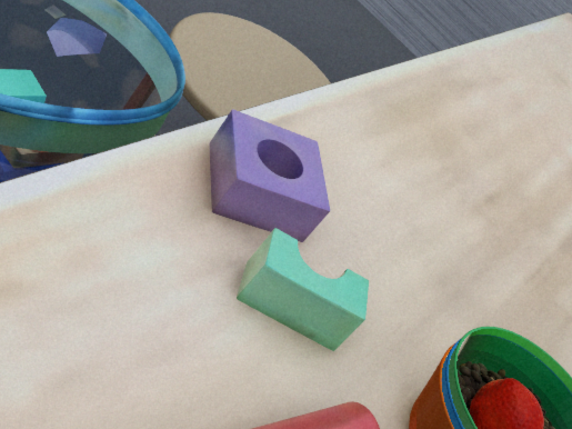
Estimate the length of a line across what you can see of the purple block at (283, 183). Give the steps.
Real size ≈ 9.4 cm
Opposite edges: (210, 156), (328, 200)
Size in pixels = √((328 − 210)² + (200 − 156)²) = 126 px
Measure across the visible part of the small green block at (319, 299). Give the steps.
Real size ≈ 8.4 cm
Opposite edges: (248, 259), (361, 322)
Size in pixels = √((361 − 248)² + (322 − 259)²) = 129 px
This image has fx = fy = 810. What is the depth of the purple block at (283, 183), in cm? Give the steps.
Distance = focal length × real size ÷ size in pixels = 810 × 9.4 ÷ 126 = 60.4 cm
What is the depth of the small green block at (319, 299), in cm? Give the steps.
Distance = focal length × real size ÷ size in pixels = 810 × 8.4 ÷ 129 = 52.7 cm
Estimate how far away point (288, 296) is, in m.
0.52
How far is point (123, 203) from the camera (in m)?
0.53
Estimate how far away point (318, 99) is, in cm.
75.2
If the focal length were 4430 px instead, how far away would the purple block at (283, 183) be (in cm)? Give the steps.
Distance = focal length × real size ÷ size in pixels = 4430 × 9.4 ÷ 126 = 330.5 cm
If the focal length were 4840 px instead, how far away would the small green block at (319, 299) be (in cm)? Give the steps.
Distance = focal length × real size ÷ size in pixels = 4840 × 8.4 ÷ 129 = 315.2 cm
